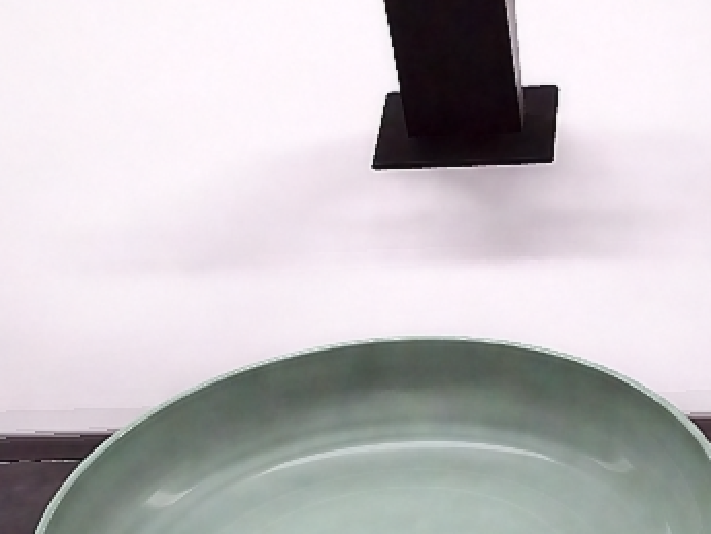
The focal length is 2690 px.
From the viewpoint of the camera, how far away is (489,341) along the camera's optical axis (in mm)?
808

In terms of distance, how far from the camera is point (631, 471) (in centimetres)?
77.7

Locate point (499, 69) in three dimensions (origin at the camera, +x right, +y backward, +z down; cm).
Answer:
(5.1, -95.4, -7.0)

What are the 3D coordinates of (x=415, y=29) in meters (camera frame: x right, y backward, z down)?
(0.021, -0.940, -0.083)

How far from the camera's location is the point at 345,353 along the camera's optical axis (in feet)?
2.678

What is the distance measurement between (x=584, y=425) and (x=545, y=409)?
0.015 metres

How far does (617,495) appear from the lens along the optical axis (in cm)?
77.4

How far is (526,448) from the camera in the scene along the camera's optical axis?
2.622 feet

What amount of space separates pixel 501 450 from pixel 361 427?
4.4cm

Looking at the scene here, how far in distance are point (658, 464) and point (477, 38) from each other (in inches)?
8.79

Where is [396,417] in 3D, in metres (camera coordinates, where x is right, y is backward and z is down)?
(0.012, -0.816, 0.046)

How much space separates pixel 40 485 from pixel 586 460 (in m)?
0.167

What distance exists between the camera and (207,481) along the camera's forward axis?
2.627 ft

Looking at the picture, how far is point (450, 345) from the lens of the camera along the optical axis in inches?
31.97

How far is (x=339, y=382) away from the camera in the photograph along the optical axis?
0.818 m

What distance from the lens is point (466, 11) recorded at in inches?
36.67
